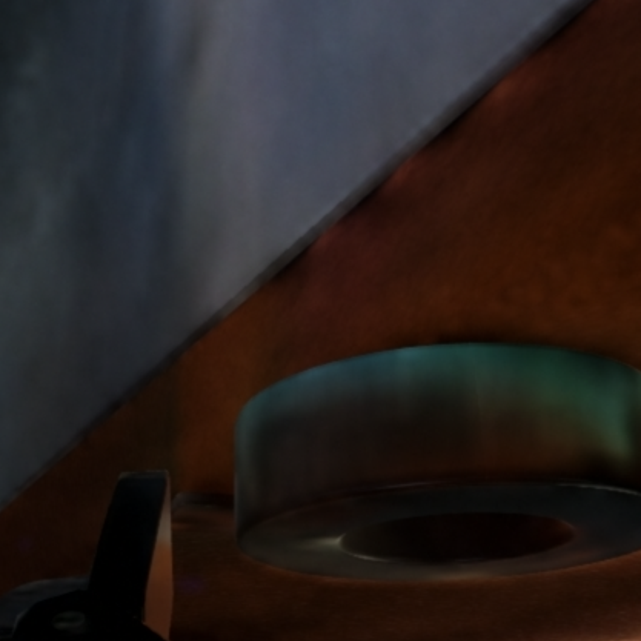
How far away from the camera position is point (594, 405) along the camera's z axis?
5.39 inches

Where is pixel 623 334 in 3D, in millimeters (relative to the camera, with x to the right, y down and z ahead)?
(39, 2, 137)

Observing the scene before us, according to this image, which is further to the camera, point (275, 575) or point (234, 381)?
point (275, 575)

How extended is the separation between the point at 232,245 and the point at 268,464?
80 millimetres

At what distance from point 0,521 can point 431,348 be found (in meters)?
0.25

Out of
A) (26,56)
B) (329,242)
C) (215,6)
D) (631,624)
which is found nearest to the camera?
(329,242)

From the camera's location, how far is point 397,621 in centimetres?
36.5

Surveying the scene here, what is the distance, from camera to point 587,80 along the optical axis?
0.13m

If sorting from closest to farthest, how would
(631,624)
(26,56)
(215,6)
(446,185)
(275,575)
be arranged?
(446,185) < (215,6) < (275,575) < (631,624) < (26,56)

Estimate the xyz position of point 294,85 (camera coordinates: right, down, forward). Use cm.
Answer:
(-0.5, -4.6, 20.2)

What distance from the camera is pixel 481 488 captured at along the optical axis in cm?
13.0

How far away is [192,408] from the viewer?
218 mm

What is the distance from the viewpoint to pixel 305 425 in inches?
5.51

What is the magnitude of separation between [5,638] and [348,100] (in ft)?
0.35

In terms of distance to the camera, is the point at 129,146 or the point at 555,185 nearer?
the point at 555,185

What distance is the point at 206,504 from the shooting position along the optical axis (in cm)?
20.0

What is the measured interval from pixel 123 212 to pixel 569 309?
183 mm

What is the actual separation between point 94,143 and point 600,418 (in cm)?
23.4

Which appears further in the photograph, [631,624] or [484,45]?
[631,624]

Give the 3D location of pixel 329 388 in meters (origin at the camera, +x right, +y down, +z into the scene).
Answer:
(0.001, 0.009, 0.139)

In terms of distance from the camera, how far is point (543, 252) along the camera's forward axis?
129mm

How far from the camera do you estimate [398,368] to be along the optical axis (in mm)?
136

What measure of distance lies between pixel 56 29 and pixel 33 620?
356 millimetres
